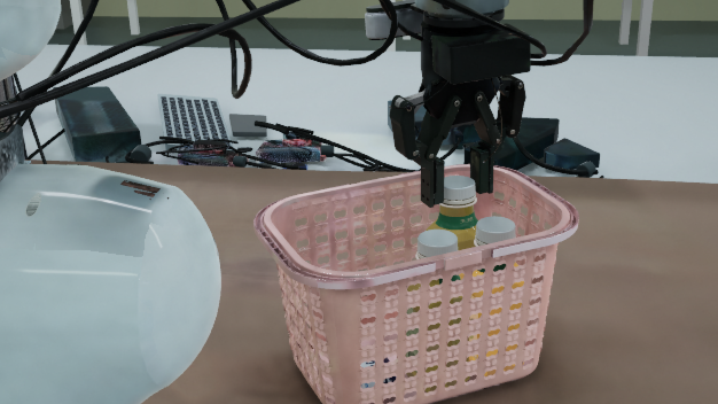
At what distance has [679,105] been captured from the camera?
1836 millimetres

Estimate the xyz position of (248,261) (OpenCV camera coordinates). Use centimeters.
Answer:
(-14.2, 7.6, 124.3)

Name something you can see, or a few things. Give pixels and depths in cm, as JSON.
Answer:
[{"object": "pink basket", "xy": [374, 324], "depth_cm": 87.4}]

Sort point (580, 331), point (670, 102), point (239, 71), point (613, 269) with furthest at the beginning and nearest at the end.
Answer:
1. point (239, 71)
2. point (670, 102)
3. point (613, 269)
4. point (580, 331)

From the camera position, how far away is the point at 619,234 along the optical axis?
4.233 feet

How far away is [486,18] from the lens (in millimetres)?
824

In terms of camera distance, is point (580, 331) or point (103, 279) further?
point (580, 331)

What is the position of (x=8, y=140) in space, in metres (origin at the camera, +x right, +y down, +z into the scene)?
(-0.158, -0.028, 0.432)

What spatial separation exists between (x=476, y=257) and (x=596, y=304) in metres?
0.309

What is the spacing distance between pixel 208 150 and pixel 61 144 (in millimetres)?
303

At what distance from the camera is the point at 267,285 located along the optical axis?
118.4cm

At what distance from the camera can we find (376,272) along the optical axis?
0.842 metres

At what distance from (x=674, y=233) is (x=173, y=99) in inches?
38.78

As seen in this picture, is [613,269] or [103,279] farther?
[613,269]

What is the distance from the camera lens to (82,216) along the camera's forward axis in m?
0.410

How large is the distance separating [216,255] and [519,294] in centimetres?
53.1

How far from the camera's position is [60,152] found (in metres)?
1.658

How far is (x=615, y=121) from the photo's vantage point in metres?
1.761
